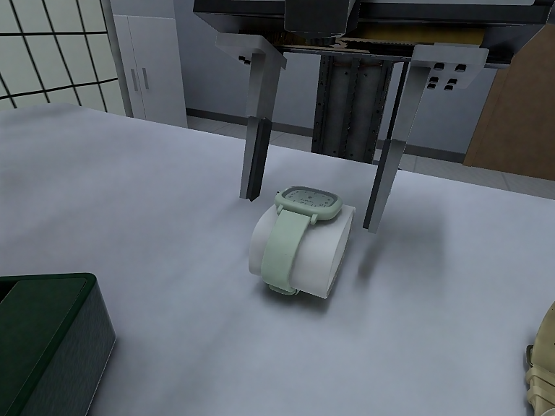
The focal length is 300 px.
The pale green watch at (289, 228) has a depth from the camera of 5.8 inches.
Comparing point (136, 249) with point (443, 314), the object at greater depth is point (136, 249).
The distance between the lens and point (276, 233) is 5.8 inches.
In this photo, of point (340, 328) and point (537, 256), the one closer to the camera is point (340, 328).
In the real scene, point (443, 314) and the pale green watch at (289, 228) are separated by 3.9 inches, point to point.
